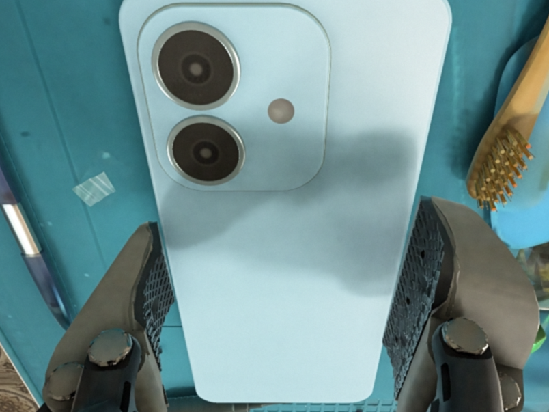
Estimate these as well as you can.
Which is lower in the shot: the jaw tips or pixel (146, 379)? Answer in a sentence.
Pixel (146, 379) is lower in the shot.
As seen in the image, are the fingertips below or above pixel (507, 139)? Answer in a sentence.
The fingertips appear below pixel (507, 139) in the image.
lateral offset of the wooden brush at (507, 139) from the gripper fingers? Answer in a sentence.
Laterally, the wooden brush at (507, 139) lies away from the gripper tips by 2.6 inches right.
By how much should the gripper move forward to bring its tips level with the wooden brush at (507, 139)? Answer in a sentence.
The fingertips would come level with the wooden brush at (507, 139) after a forward move of 0.5 inches.
